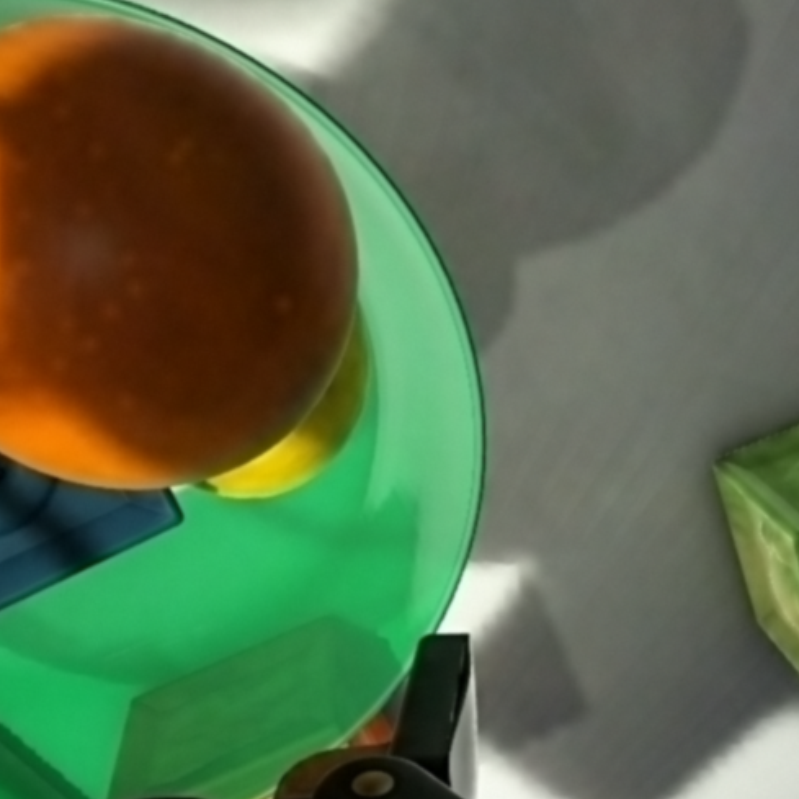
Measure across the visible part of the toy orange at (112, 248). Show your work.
True size ~ 6.4 cm
Endpoints: (8, 457), (212, 49)
Size in the image = sqrt((212 - 8)**2 + (457 - 49)**2) = 456 px
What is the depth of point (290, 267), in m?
0.154
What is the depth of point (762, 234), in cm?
28.8
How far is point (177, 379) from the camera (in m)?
0.149
